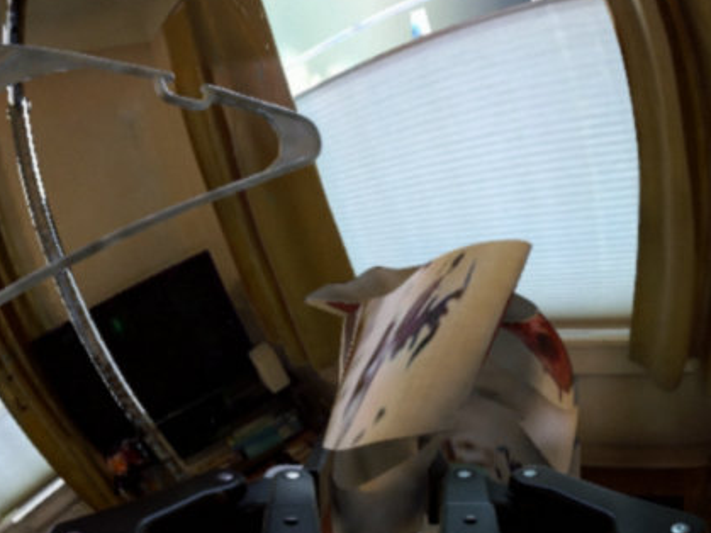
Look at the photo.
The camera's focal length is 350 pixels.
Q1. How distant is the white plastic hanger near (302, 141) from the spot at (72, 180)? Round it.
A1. 179 cm.

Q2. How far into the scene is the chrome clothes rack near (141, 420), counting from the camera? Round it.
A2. 35 cm.

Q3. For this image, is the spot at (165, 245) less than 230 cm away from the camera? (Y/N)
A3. Y.

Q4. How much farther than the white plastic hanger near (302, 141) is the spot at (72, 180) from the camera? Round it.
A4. 107 cm.

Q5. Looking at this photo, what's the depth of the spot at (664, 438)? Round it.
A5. 85 cm.

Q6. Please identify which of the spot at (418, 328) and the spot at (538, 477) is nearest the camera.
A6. The spot at (538, 477).

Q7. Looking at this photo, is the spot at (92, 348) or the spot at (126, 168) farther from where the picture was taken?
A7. The spot at (126, 168).

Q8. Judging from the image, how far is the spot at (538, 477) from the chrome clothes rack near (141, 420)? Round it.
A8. 44 cm.

